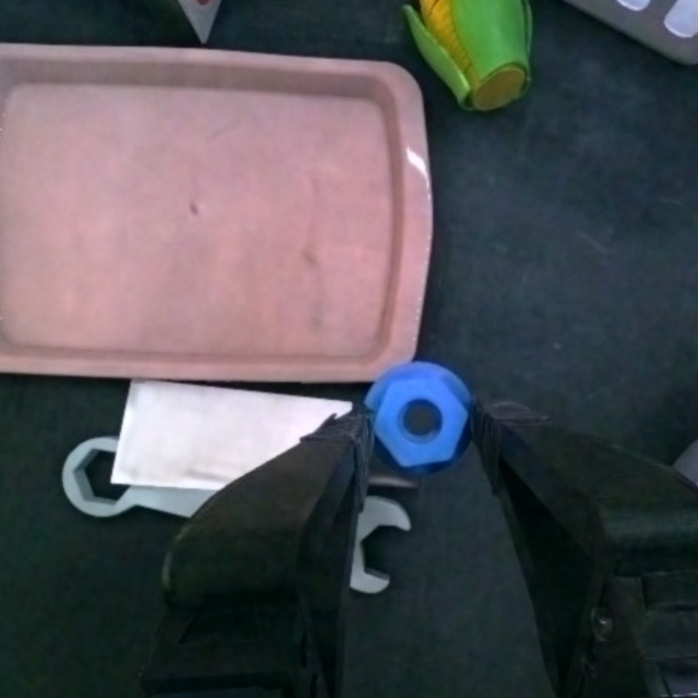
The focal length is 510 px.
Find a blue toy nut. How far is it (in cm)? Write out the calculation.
Pixel: (394, 402)
Opposite edges: (411, 362), (430, 473)
Size in pixels = sqrt((430 - 411)**2 + (473 - 362)**2) = 113 px
Real size ~ 3.4 cm
Distance from the camera = focal length * real size / size in pixels = 510 * 3.4 / 113 = 15.3 cm
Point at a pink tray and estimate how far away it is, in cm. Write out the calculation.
Pixel: (95, 217)
Opposite edges: (176, 380), (185, 48)
Size in pixels = sqrt((185 - 176)**2 + (380 - 48)**2) = 332 px
Real size ~ 15.1 cm
Distance from the camera = focal length * real size / size in pixels = 510 * 15.1 / 332 = 23.2 cm
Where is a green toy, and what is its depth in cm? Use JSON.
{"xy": [457, 84], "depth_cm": 22.3}
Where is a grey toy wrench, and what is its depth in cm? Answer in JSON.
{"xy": [99, 508], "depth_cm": 23.4}
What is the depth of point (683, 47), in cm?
23.4
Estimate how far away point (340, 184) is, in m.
0.245
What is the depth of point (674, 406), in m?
0.254
